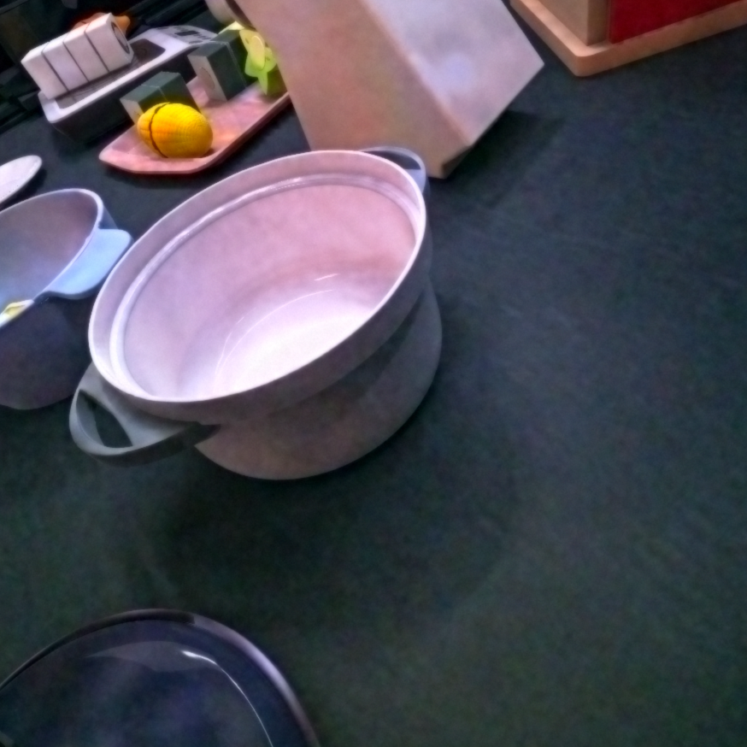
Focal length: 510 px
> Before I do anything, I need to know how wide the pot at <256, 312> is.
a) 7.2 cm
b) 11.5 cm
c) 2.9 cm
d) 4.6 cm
b)
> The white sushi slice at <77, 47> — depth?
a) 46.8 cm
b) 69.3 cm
a)
